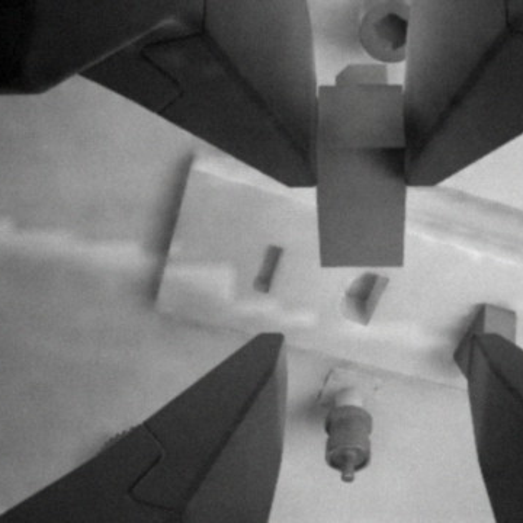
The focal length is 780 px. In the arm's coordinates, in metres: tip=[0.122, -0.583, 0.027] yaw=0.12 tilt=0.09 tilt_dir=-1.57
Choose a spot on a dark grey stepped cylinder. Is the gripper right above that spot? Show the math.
Dark grey stepped cylinder: pixel (343, 426)
Going straight down, the gripper lands at: (372, 121)
Gap right in the picture ≈ -0.007 m
Gap up in the picture ≈ -0.095 m
Picture right, in the arm's axes = (cos(yaw), sin(yaw)) = (cos(0.12), sin(0.12)) = (0.993, 0.120)
Picture up, in the arm's axes = (-sin(yaw), cos(yaw)) = (-0.120, 0.993)
Move = gap right * picture right + gap up * picture up = -0.007 * (0.993, 0.120) + (-0.095) * (-0.120, 0.993) = (0.004, -0.095) m
Goal = tip + move = (0.122, -0.583) + (0.004, -0.095) = (0.126, -0.678) m
Distance to move = sqrt(0.004^2 + (-0.095)^2) = 0.095 m
Lined up (within 0.02 m)? 0.095 >= 0.02, so no
